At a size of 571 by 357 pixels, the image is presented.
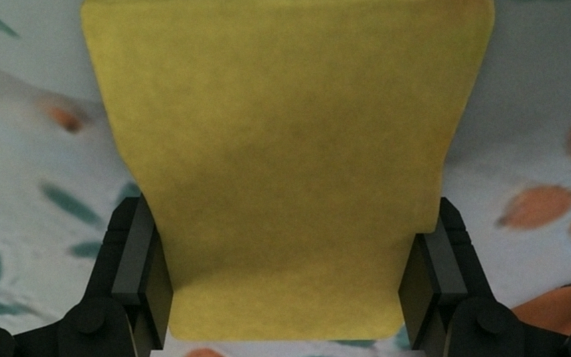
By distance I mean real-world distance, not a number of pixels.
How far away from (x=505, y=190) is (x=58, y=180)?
0.134 metres

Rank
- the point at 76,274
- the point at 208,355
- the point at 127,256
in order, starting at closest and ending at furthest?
the point at 127,256
the point at 76,274
the point at 208,355

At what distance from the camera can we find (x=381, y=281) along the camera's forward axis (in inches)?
4.53

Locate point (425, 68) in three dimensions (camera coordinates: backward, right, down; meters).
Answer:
(-0.077, 0.022, -0.018)

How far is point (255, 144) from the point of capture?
0.086 m

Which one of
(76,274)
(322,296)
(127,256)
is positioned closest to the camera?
(127,256)

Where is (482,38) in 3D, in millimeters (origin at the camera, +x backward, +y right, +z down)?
(-74, 30, -21)

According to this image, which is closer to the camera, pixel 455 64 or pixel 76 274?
pixel 455 64

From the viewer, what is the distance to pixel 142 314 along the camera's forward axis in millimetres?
94

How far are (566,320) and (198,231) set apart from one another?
15.1cm

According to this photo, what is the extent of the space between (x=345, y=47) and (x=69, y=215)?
0.371 ft

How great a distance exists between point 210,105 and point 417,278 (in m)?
0.058

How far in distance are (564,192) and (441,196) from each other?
0.037 meters

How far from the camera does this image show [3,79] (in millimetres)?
117

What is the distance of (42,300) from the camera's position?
0.179 metres

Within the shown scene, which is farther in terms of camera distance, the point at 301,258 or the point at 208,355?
the point at 208,355

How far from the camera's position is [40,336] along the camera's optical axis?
0.288ft

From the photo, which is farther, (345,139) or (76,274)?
(76,274)

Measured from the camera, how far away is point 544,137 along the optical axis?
0.133 metres

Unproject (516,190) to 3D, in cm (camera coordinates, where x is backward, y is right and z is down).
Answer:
(-14.6, 7.0, 0.4)

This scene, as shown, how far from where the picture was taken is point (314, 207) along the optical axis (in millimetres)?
98

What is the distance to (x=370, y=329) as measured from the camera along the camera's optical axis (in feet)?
0.427

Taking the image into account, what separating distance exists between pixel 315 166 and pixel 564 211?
104 millimetres
